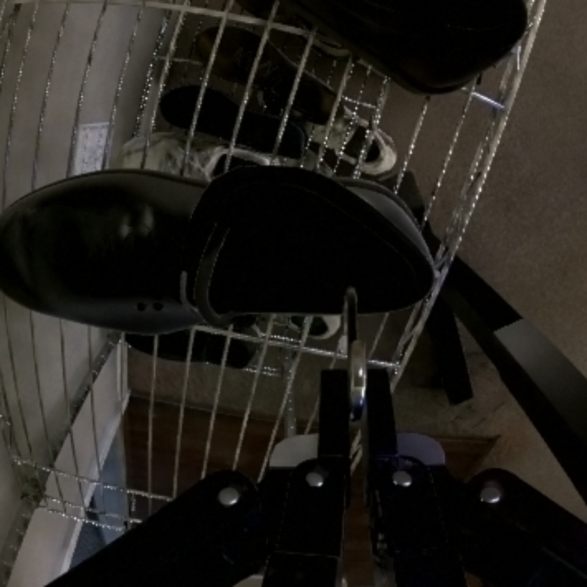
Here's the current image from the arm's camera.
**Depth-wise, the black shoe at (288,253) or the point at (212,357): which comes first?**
black shoe at (288,253)

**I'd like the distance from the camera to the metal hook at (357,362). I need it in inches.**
4.0

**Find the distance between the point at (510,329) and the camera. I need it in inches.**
18.0

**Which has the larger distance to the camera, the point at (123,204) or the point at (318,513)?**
point at (123,204)

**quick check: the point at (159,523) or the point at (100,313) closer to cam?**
point at (159,523)

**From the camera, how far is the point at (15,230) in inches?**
8.7

